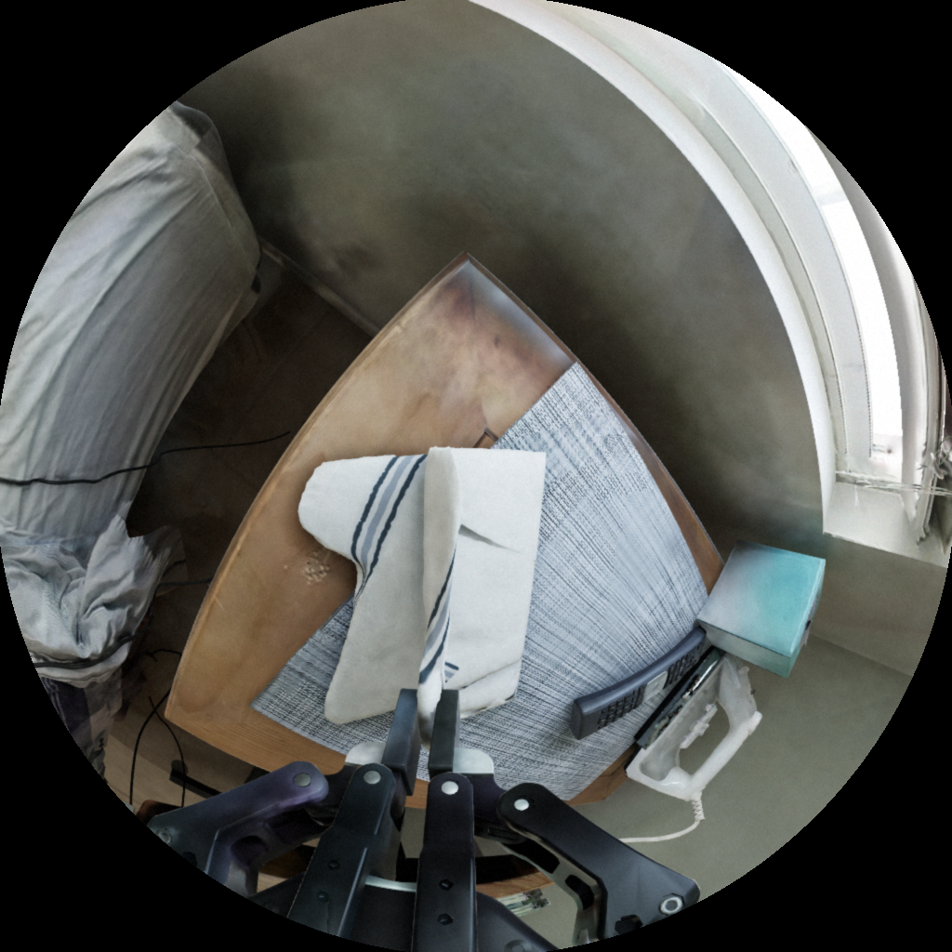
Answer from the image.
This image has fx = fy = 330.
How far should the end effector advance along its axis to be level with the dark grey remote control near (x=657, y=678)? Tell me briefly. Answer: Something like 5.3 inches.
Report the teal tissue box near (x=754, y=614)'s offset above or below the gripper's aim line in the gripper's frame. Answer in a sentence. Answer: Move the gripper 3.1 inches down.
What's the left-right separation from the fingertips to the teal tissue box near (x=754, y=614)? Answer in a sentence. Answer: I'd say 12.4 inches to the right.
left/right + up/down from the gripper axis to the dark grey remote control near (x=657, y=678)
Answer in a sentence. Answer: Move 7.9 inches to the right and 5.3 inches down.
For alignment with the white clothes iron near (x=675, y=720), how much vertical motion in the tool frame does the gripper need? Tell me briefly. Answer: About 9.9 inches down.
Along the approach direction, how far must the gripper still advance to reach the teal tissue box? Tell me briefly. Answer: Something like 5.2 inches.
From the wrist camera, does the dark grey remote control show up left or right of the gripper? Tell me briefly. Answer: Right, judging by the image.
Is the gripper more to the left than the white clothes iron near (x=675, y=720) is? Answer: Yep.
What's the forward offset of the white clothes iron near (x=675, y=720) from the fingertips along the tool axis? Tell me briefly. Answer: 6.2 inches more.
